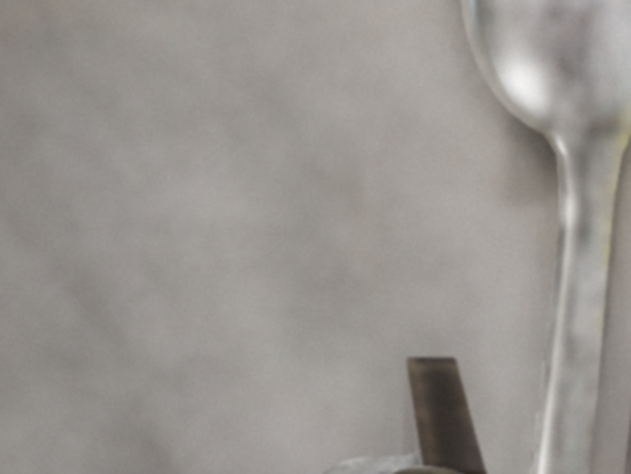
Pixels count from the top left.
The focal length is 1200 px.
The surface at x=199, y=457 is it farther from camera than the spoon @ x=617, y=7? Answer: yes
Tell me the distance from the viewpoint to the surface at x=394, y=40. In inches, please. No need to be exact. Just the number. Answer: 7
Tell me the distance from the camera to the surface at x=572, y=179. In inches, please. No need to be exact. Just the number. Answer: 7
Compute the depth of the surface at x=198, y=208 in camera coordinates. In inches, please. No need to be exact. Just the number. Answer: 8
How far from the surface at x=572, y=179 is the spoon @ x=617, y=7? In inches, please. No need to be exact. Just the number. Answer: 1
Checking: how far is the surface at x=593, y=182 from my camera right now? In inches, please. No need to be exact. Just the number. Answer: 7
